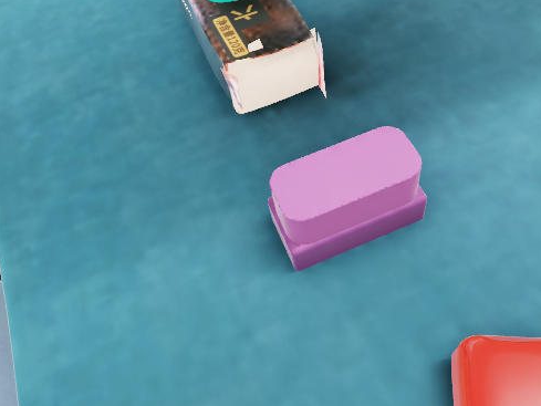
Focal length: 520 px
how far away is the spot at pixel (64, 292) from the purple block at pixel (326, 190)
A rough figure will do. Don't use digits.
Answer:
Thirteen centimetres
Find the distance between the spot at pixel (480, 346) and the camera. A rough figure will do. Don't use digits.
Answer:
Eighteen centimetres
At what distance from the camera does the purple block at pixel (326, 190) appear? A rough figure will do. Don't use digits.
Answer:
Twenty-one centimetres
how much behind the spot at pixel (144, 243) is the spot at pixel (121, 75)
A rough figure will do. Don't use digits.
Answer:
Seven centimetres
